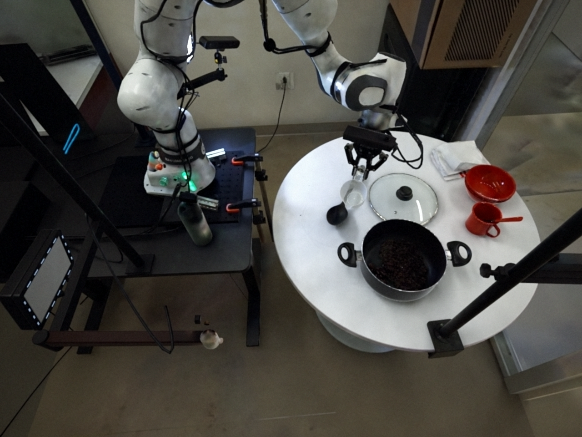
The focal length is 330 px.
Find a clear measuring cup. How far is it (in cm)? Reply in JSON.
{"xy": [356, 188], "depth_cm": 107.8}
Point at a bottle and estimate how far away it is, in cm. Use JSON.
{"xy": [198, 227], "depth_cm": 88.7}
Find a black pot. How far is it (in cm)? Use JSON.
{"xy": [435, 271], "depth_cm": 100.9}
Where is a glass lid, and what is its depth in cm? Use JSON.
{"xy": [400, 204], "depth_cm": 115.7}
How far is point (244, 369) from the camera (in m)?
1.569
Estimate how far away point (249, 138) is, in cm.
121.9
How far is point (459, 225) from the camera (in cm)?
113.4
